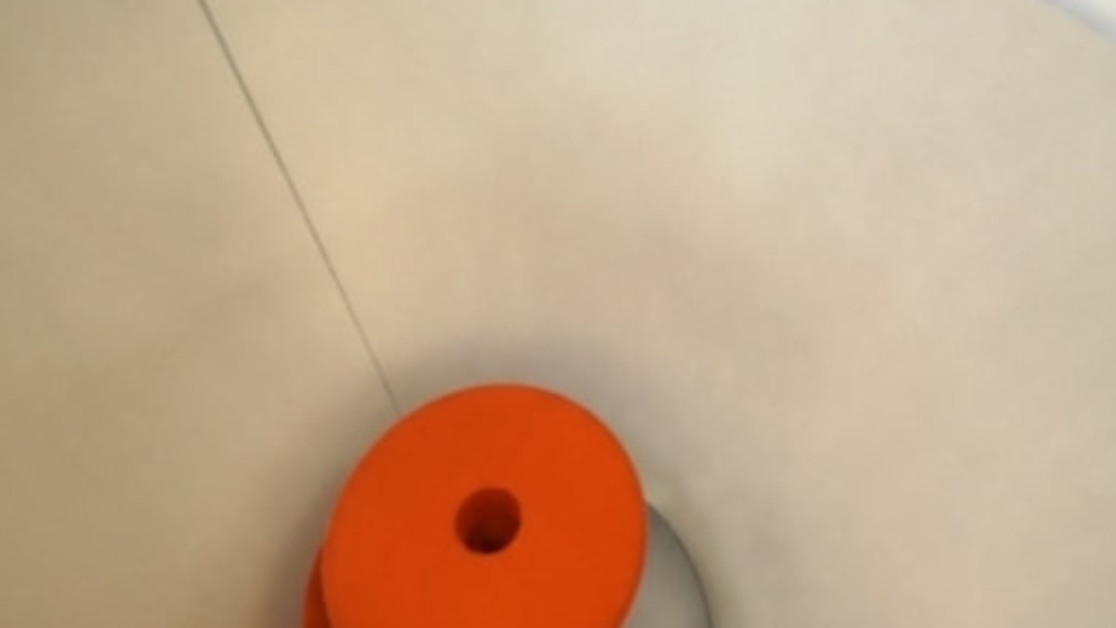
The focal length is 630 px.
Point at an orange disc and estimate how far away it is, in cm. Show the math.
Location: (385, 611)
Opposite edges: (345, 483), (625, 623)
Size in pixels = √((625 - 345)² + (623 - 483)²) = 313 px
Real size ≈ 3.6 cm
Distance = focal length × real size / size in pixels = 630 × 3.6 / 313 = 7.2 cm
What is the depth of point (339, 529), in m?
0.07
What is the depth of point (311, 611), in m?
0.08
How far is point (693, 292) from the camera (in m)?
0.08
